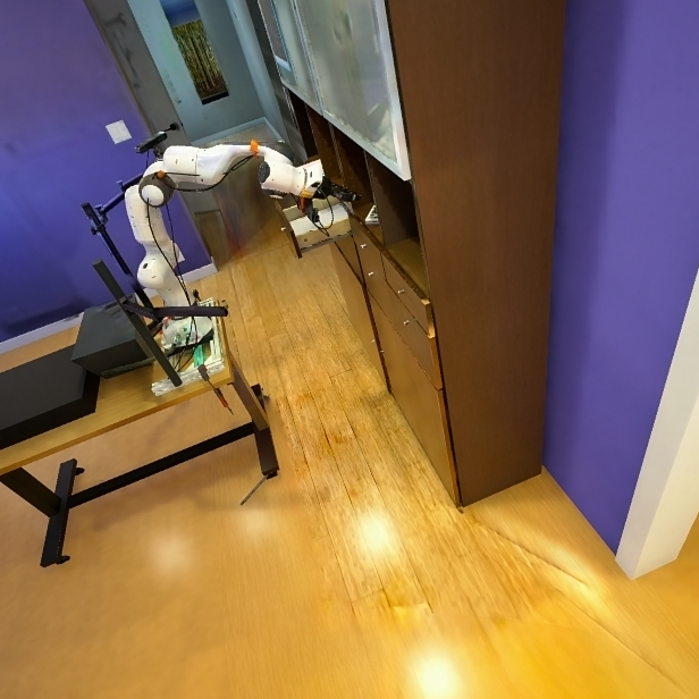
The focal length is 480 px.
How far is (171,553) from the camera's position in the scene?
2.167 metres

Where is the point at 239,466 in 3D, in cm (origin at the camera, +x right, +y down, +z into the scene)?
(-56.0, 60.2, 244.7)

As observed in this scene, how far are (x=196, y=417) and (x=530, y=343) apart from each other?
1.987 meters

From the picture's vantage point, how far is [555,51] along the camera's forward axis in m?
1.014

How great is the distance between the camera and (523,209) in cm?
122.1

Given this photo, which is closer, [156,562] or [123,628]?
[123,628]

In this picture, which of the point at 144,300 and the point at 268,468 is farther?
the point at 268,468

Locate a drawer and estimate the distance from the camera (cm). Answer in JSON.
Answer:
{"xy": [410, 300], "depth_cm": 145.3}

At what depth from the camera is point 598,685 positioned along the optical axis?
147.4cm

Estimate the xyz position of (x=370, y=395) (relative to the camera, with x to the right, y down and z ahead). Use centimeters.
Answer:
(11.4, 25.1, 260.4)

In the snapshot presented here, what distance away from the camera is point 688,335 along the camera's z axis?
100.2 centimetres

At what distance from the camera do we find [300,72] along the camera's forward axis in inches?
68.10

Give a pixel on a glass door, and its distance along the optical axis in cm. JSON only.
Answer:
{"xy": [340, 72], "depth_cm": 125.2}

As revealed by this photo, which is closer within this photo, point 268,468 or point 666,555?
point 666,555

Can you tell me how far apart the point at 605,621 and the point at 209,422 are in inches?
81.56

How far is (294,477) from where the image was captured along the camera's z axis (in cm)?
232.1

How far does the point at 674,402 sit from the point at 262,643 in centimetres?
161.0

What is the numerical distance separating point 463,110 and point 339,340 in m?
2.058

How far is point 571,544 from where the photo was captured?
1.799 m
